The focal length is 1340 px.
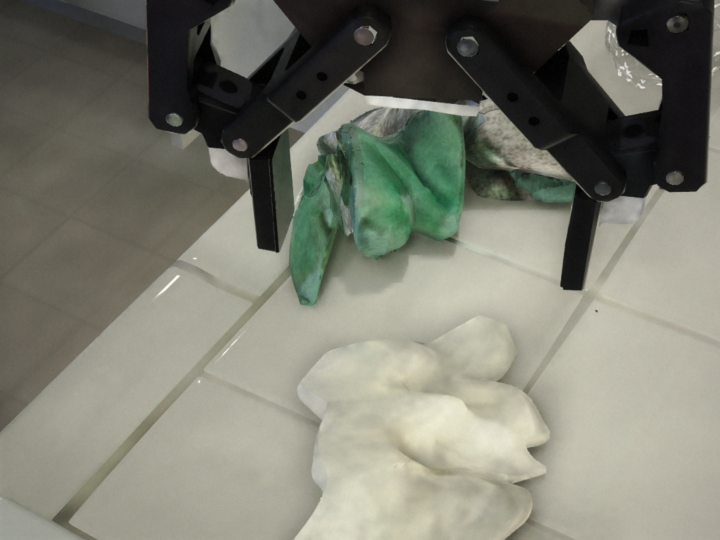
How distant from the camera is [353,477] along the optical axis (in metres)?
0.439

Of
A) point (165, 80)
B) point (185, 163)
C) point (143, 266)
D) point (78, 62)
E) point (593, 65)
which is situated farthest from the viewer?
point (78, 62)

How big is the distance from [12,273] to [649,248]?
4.755 ft

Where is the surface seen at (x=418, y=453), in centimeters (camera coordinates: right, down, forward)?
(2.0, 6.3, 46.0)

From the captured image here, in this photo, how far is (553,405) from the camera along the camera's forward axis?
49.2 cm

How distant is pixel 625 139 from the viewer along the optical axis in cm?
35.6

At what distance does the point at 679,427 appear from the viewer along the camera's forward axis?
0.484 m

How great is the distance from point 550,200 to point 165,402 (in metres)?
0.186

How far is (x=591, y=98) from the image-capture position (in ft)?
1.171

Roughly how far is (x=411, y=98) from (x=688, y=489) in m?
0.190

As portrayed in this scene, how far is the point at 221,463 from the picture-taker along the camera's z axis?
477 mm

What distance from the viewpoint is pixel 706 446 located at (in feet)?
1.565

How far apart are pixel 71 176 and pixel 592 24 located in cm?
145.7

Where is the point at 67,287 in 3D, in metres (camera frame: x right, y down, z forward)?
(-0.403, 0.025, 1.846)

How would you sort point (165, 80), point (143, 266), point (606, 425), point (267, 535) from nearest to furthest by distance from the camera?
1. point (165, 80)
2. point (267, 535)
3. point (606, 425)
4. point (143, 266)

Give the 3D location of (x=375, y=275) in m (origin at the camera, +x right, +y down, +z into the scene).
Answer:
(0.006, 0.002, 0.544)

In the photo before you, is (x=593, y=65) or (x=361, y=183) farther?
(x=593, y=65)

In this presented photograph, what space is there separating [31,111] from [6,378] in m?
0.570

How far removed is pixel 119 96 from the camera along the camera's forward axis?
84.96 inches

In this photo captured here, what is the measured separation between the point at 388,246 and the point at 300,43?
0.564 ft

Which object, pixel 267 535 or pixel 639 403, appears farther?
pixel 639 403

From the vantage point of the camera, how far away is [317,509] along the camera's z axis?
1.432 ft
